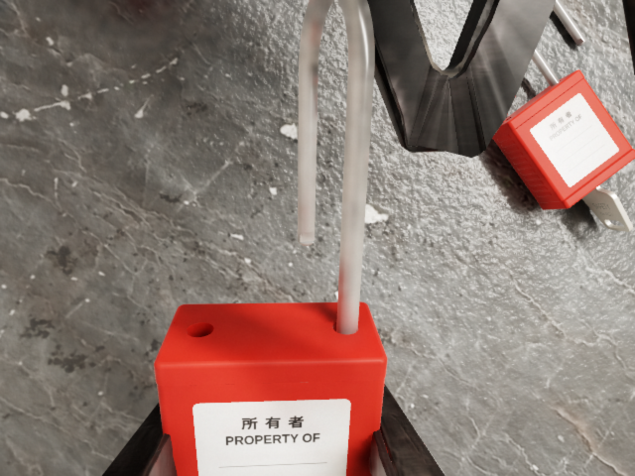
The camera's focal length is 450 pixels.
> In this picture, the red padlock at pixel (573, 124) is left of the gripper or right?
Right
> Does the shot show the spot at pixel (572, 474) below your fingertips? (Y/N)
Y
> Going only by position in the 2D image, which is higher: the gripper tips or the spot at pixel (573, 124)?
The spot at pixel (573, 124)
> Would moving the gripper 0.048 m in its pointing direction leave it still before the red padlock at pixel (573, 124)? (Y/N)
Y
